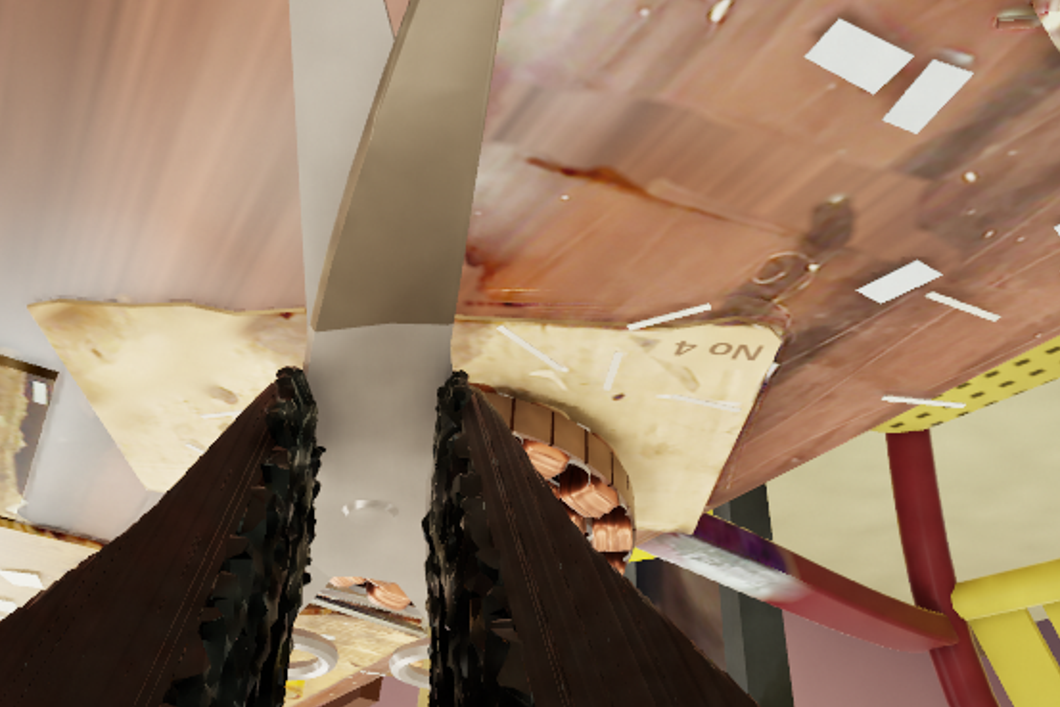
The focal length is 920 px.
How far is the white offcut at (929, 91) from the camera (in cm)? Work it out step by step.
Real size ≈ 1.8 cm
Edges: (898, 126), (954, 65)
Size in the image = √((954 − 898)² + (126 − 65)²) = 83 px
Depth = focal length × real size ÷ size in the image = 920 × 1.8 ÷ 83 = 20.0 cm
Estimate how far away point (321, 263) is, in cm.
7.9
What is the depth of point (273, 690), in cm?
8.1
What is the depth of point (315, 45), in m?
0.060
